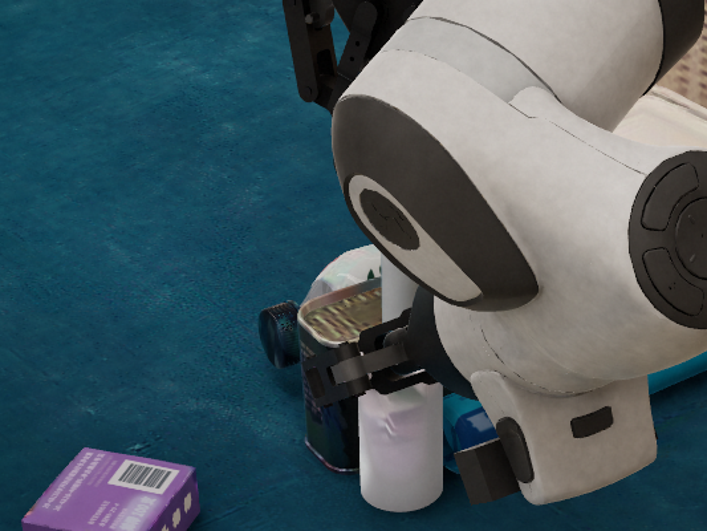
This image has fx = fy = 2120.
> Please report the distance between the lens and pixel (581, 299). Measure in centimetres.
Pixel (581, 299) sits about 82.8 centimeters away.
> How far apart are pixel (581, 299) and pixel (431, 360) in real space, point to point? Measure in centimetres.
Roughly 17.4 centimeters.
> Answer this for the image: pixel (102, 463) closer to the camera than pixel (580, 238)? Answer yes or no.
no
> What depth does the camera see pixel (431, 360) at? Measure in centimetres.
I'd estimate 99.1 centimeters.
> How much distance separates the camera from pixel (659, 167)? Measure in centimetres.
About 80.8 centimeters.
> How far is pixel (658, 385) from where the picture was taken? Measure in centimetres.
Around 122.3 centimeters.
> Find the depth of pixel (362, 477). Measure in centimetres.
Roughly 116.4 centimeters from the viewpoint.
